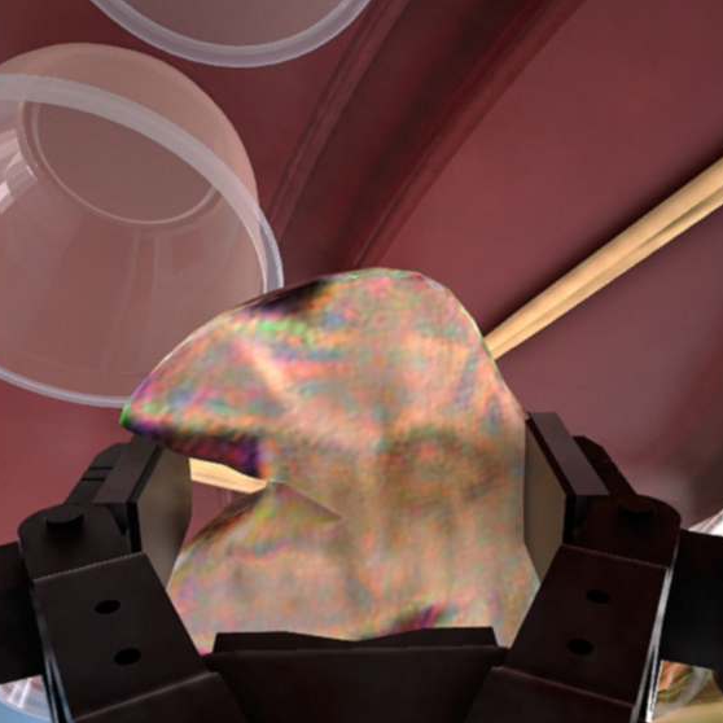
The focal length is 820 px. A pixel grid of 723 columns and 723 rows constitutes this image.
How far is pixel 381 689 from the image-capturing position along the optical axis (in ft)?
0.264

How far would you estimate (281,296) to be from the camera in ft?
0.430

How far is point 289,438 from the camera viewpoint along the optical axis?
0.134 m

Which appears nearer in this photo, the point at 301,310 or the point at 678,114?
the point at 301,310

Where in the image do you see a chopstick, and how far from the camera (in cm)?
(613,254), 25.5 cm

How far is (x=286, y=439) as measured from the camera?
13.5 cm

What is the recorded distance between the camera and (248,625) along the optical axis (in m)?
0.147

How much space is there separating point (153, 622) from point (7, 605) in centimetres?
3.5

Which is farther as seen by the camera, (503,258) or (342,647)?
(503,258)

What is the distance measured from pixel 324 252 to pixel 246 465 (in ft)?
0.614

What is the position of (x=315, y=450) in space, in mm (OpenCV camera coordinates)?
(-8, 15, 135)

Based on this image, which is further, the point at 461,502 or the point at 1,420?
the point at 1,420

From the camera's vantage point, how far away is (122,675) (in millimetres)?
74

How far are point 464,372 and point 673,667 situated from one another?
0.357 metres

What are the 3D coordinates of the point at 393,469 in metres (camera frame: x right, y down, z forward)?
(0.006, 0.019, 0.143)

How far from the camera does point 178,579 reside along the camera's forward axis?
14.6cm

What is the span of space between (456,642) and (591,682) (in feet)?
0.064

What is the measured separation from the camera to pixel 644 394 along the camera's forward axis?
1.023 feet
